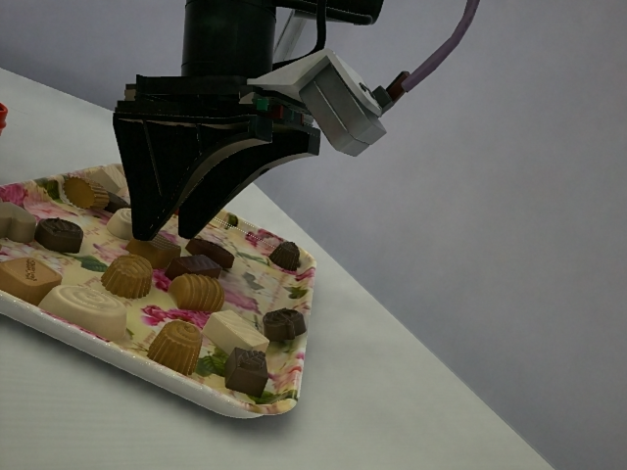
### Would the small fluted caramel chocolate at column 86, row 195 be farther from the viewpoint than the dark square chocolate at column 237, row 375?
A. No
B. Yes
B

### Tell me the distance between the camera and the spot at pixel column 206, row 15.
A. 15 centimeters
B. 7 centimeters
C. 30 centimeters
C

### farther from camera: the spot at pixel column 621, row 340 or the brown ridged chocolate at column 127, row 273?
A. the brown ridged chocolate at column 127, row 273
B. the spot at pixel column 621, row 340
B

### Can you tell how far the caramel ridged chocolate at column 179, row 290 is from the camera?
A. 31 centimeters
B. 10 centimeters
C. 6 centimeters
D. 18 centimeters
A

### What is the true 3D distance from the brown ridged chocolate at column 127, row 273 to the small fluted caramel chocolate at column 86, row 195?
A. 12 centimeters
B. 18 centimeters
A

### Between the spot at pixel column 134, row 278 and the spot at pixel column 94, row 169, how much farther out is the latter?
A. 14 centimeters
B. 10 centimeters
A

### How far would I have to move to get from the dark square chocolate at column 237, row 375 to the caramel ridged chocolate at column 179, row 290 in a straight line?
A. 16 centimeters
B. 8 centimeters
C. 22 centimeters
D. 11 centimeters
B

